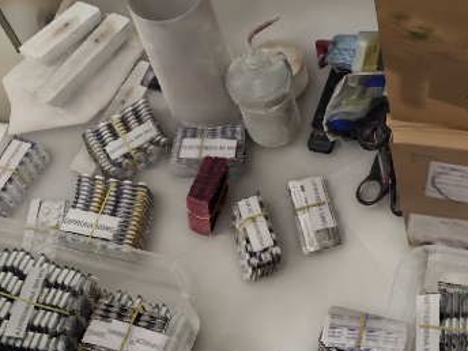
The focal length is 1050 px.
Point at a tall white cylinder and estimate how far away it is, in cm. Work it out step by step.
Position in the image: (189, 68)
Edges: (149, 61), (223, 31)
Size in pixels = sqrt((223 - 149)**2 + (61 - 31)**2) = 80 px
True size ~ 9.2 cm
Distance = focal length * true size / size in pixels = 1050 * 9.2 / 80 = 120.8 cm
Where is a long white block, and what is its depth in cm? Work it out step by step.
Position in the image: (94, 48)
Edges: (46, 103), (126, 17)
Size in pixels = sqrt((126 - 46)**2 + (103 - 17)**2) = 117 px
True size ~ 15.4 cm
Distance = focal length * true size / size in pixels = 1050 * 15.4 / 117 = 138.2 cm
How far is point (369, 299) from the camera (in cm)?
119.8
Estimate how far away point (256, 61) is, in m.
1.213
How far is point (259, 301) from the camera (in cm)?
120.6
